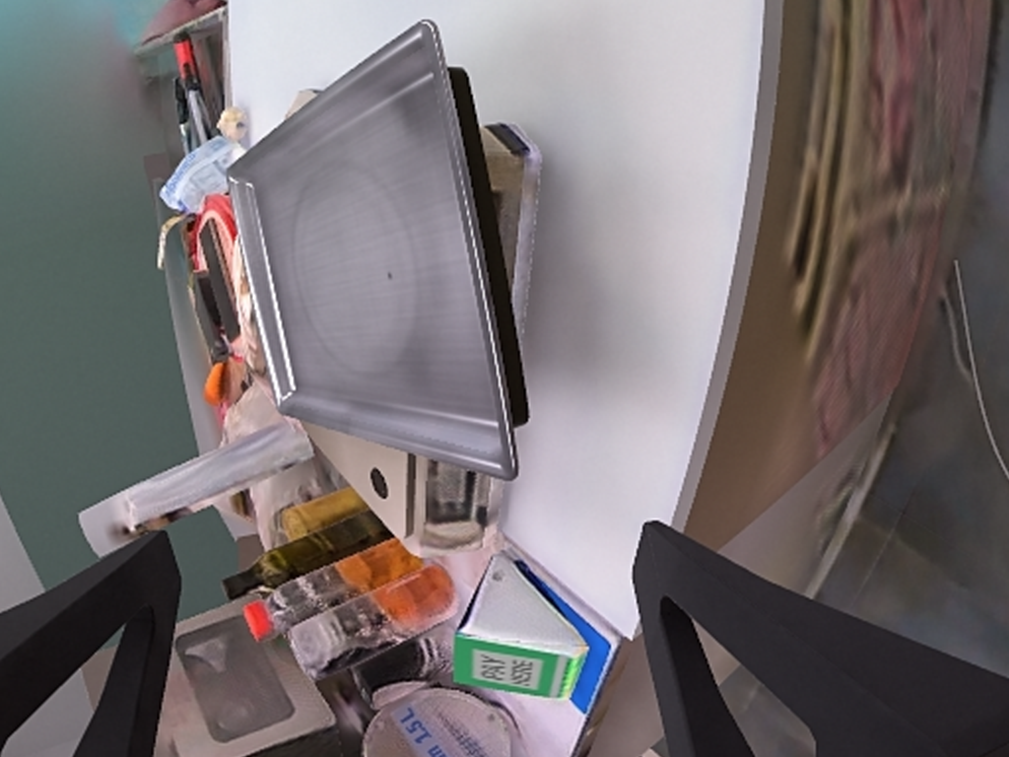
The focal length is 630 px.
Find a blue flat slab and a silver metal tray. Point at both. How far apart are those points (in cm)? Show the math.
Blue flat slab: at (592, 665), depth ≈ 48.2 cm
Silver metal tray: at (339, 340), depth ≈ 48.3 cm
Gap across the image ≈ 33.9 cm
Depth gap = 48.3 - 48.2 = 0.1 cm
Total distance = √(gap across the image² + depth gap²) = √(33.9² + 0.1²) = 33.9 cm
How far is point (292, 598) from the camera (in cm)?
63.6
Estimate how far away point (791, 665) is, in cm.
6.2
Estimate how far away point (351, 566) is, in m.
0.68
